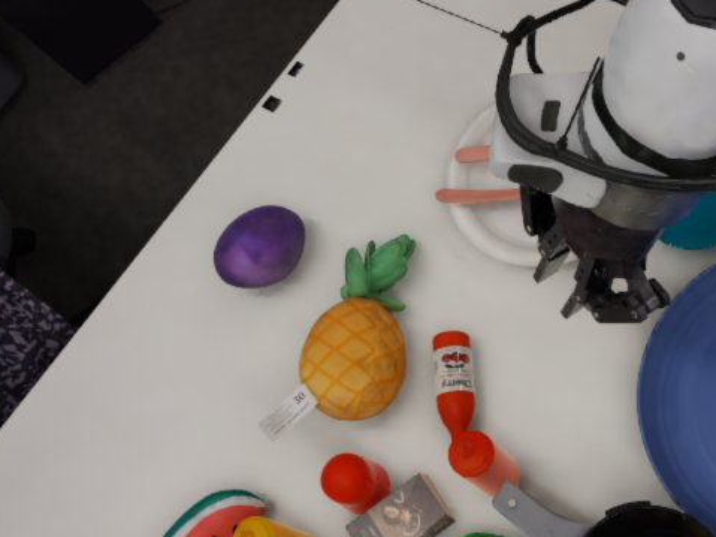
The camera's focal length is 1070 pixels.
* **Euclidean distance the toy pineapple at pixel column 344, row 344 to the purple oval toy at pixel column 268, row 243:** 0.139 m
* **the pink fork at pixel column 511, row 193 camera range:** 0.914 m
* **the small printed box at pixel column 381, row 524 → the red ketchup bottle at pixel column 480, row 471 length:** 0.124 m
* **nearest to cam (the toy pineapple at pixel column 344, row 344|the spot at pixel column 56, row 261):** The toy pineapple at pixel column 344, row 344
* **camera depth of the red ketchup bottle at pixel column 480, row 471:** 0.765 m
* **the small printed box at pixel column 381, row 524 distance to camera:** 0.850 m
